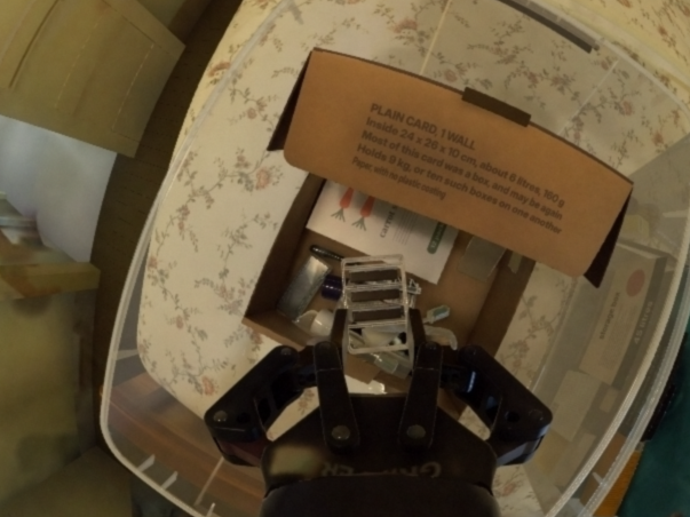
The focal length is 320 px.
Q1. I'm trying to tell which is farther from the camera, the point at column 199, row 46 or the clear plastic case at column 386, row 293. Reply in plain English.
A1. The point at column 199, row 46 is farther.

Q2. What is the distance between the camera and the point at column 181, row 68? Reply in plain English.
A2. That's 1348 millimeters.

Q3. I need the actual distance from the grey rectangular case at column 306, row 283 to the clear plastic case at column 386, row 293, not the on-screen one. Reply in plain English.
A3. Best guess: 251 millimeters.

